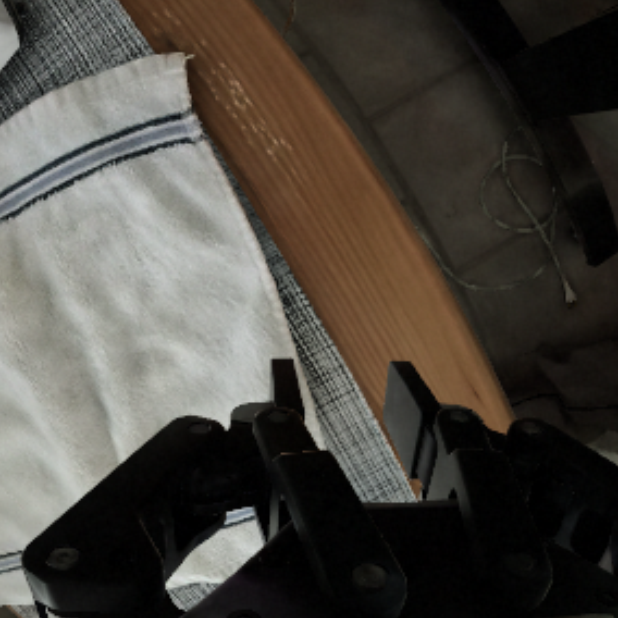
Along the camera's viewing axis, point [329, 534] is 7.9cm out.
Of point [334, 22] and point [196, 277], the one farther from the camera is point [334, 22].
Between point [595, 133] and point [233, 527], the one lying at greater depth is point [595, 133].
